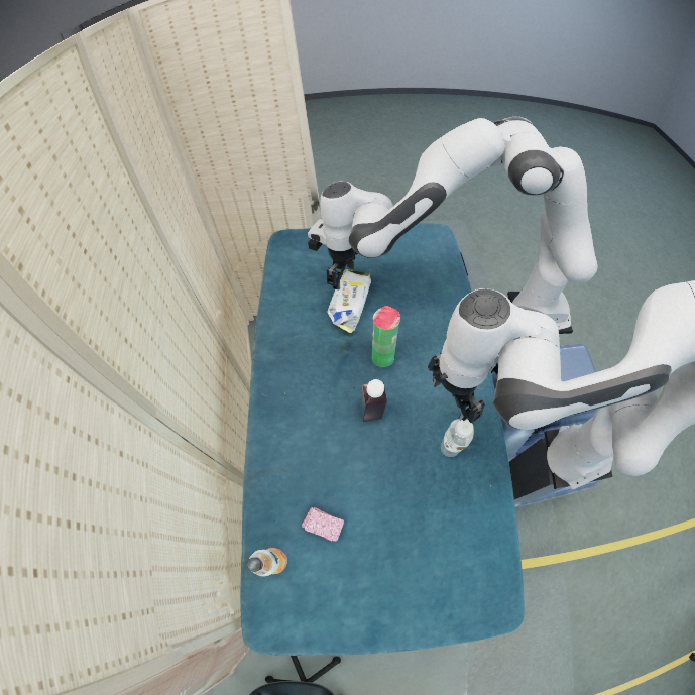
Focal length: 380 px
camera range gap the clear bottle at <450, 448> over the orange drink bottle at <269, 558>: 17.8 centimeters.
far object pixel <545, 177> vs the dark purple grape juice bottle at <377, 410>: The dark purple grape juice bottle at <377, 410>.
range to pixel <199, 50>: 81.3 centimeters.
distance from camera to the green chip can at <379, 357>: 105.1 centimeters.
